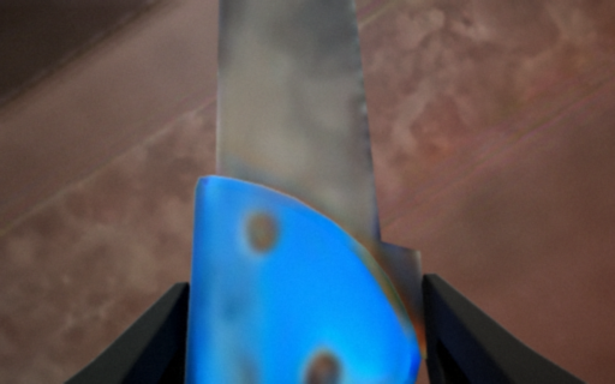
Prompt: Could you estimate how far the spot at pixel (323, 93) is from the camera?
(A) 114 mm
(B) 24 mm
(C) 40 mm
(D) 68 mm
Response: (A)

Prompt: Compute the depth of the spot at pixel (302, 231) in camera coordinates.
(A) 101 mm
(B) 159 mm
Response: (A)

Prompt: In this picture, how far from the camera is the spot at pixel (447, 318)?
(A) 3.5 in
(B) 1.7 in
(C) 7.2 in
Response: (A)

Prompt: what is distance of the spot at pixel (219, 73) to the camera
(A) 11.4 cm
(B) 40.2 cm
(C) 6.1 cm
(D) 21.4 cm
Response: (A)

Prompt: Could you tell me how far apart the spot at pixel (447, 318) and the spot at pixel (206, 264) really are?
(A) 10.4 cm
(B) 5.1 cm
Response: (B)

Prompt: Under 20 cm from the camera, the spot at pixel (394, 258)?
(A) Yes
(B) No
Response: (A)

